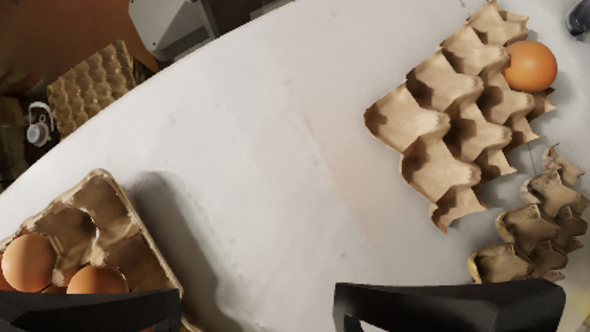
Input: Work out where to send the fingers, relative to themselves, to reach point column 452, row 41. Roughly is fine.
Output: 0.17 m to the right / 0.15 m up / 0.11 m forward.
Input: Does the TCP fall short of point column 430, row 184 after 0.2 m along its heading?
Output: No.
Input: If the end effector wanted to touch point column 467, row 54, how should it shift along each of its own axes? Roughly is fine.
Output: 0.18 m to the right / 0.14 m up / 0.11 m forward.
Input: In this picture, the small egg tray near column 536, row 252 is left of the gripper or right?
Output: Right.
Input: Should you shift left or right to be lined up with point column 430, row 184?
Output: Right.
Input: Distance the end effector must still advance to come level with the small egg tray near column 536, row 252? Roughly is fine.
Output: About 0.10 m.
